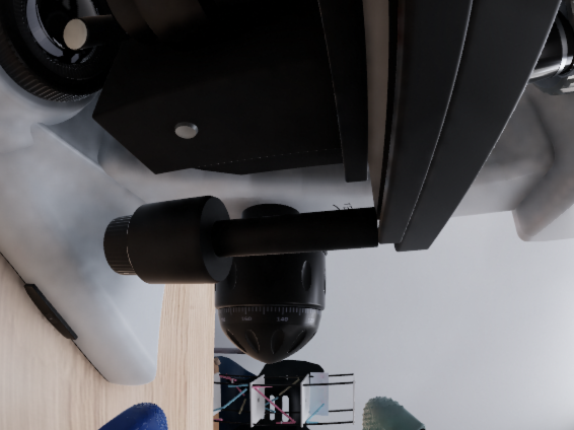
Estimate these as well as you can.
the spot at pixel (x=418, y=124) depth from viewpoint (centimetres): 3.6
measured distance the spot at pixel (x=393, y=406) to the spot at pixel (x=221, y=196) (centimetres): 11.0
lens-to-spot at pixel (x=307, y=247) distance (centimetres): 8.2
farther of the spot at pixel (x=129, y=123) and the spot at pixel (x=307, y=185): spot at pixel (x=307, y=185)
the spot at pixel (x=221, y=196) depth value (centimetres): 14.4
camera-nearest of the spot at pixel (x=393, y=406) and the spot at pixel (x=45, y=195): spot at pixel (x=393, y=406)
